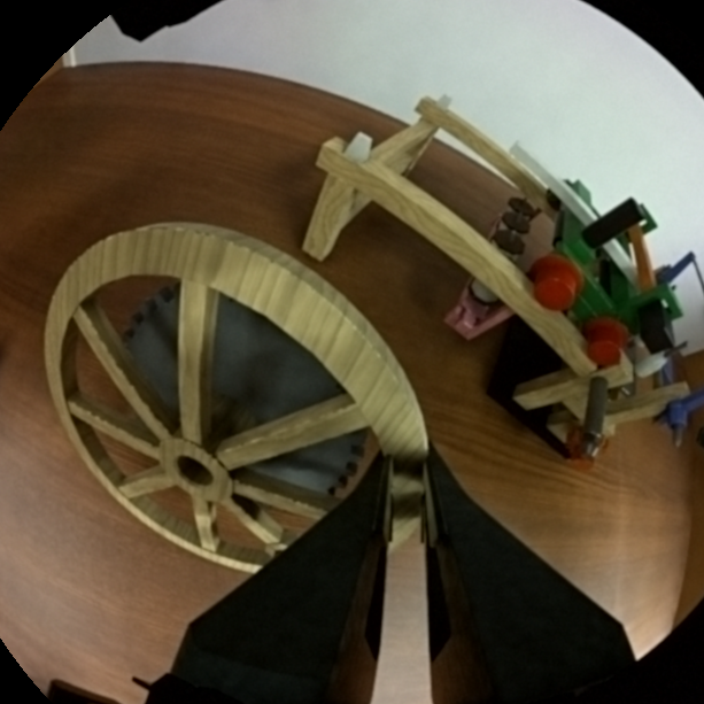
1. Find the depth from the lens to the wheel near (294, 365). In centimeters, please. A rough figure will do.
10 centimeters.
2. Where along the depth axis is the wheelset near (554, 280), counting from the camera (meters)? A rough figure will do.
0.14 meters.
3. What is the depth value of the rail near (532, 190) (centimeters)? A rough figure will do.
23 centimeters.
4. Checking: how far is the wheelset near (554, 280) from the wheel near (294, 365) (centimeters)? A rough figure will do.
14 centimeters.
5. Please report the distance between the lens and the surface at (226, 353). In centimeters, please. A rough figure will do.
10 centimeters.
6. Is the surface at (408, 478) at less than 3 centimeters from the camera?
No.
